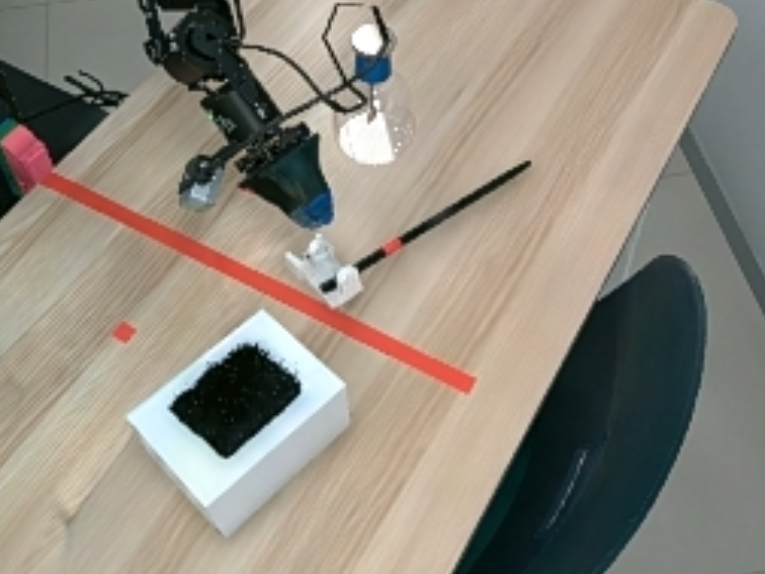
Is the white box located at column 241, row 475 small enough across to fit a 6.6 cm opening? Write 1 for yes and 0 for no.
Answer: 0
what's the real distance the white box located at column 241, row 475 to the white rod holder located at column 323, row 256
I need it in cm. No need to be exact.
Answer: Approximately 26 cm.
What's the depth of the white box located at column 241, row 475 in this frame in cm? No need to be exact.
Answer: I'd estimate 84 cm.
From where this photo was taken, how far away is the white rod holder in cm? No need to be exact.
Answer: That's 102 cm.
